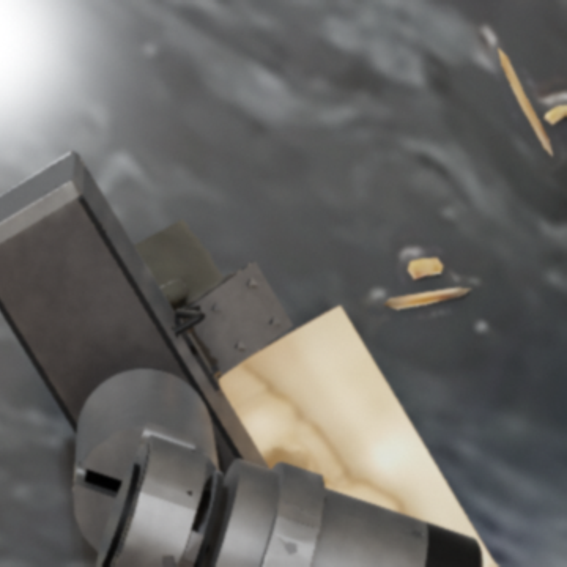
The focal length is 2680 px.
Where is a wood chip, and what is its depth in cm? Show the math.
Position in the image: (399, 304)
Opposite edges: (383, 305), (469, 291)
Size in pixels = sqrt((469 - 383)^2 + (305 - 291)^2) = 87 px
True size: about 3.7 cm
Depth = focal length * true size / size in pixels = 2680 * 3.7 / 87 = 114.0 cm
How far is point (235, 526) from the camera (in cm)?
72.0
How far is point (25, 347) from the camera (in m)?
0.873
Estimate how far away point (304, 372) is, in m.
1.122
